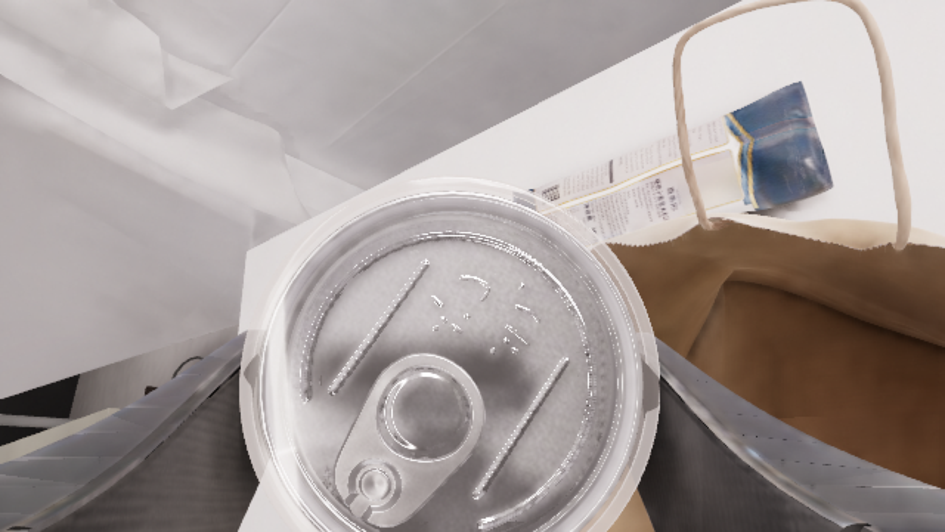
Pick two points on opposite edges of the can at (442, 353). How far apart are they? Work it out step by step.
Actual size ≈ 7.2 cm
Endpoints: (242, 353), (657, 353)
Apparent size = 657 − 242 = 415 px
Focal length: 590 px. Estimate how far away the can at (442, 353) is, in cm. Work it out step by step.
Distance from the camera = focal length × actual size / apparent size = 590 × 7.2 / 415 = 10.2 cm
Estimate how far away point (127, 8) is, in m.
0.934
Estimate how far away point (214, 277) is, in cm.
112.8
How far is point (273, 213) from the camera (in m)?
1.223
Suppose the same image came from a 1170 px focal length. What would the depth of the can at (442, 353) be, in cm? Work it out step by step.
Distance from the camera = focal length × actual size / apparent size = 1170 × 7.2 / 415 = 20.3 cm
